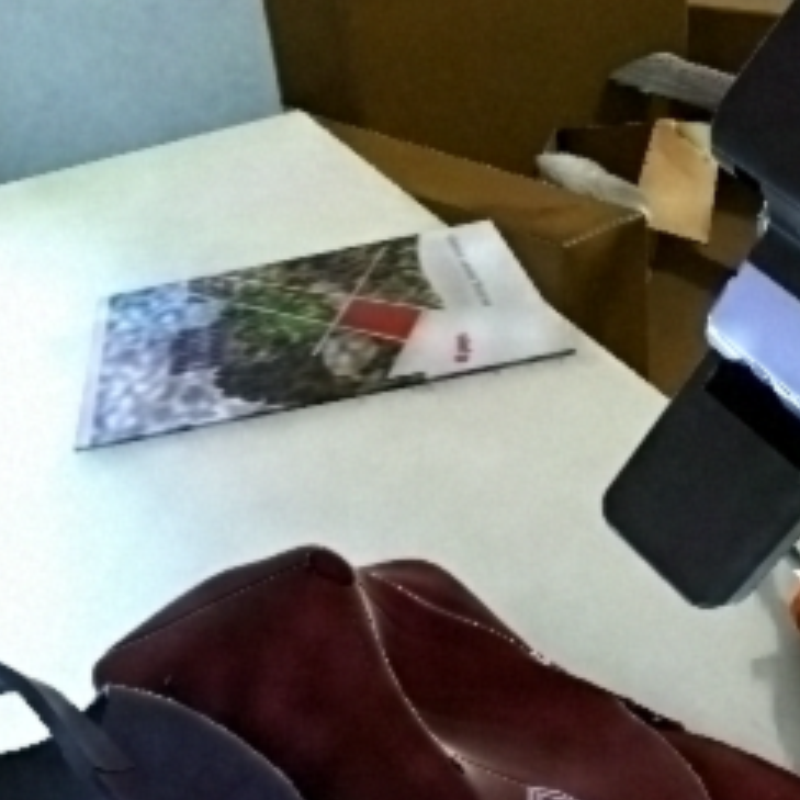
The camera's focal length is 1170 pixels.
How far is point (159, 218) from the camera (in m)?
0.95
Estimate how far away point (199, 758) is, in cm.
23.8
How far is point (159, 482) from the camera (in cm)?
60.0
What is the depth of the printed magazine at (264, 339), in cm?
71.2
